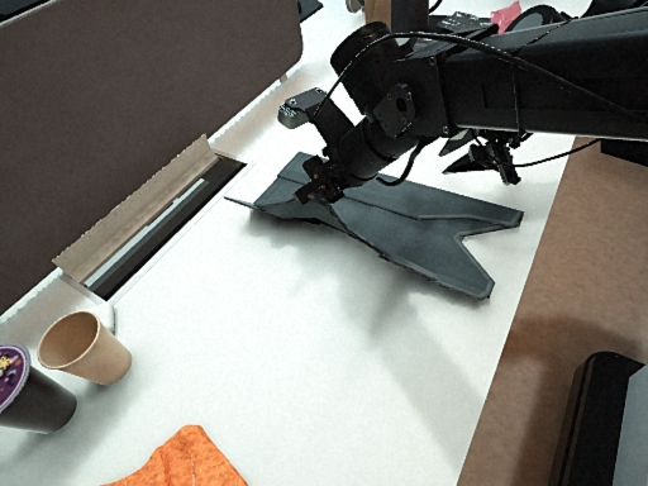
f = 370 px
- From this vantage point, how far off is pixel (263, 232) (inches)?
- 24.9 inches
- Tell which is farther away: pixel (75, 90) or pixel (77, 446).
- Pixel (75, 90)
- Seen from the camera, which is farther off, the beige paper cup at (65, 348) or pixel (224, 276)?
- Pixel (224, 276)
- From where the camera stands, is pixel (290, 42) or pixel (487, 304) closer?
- Pixel (487, 304)
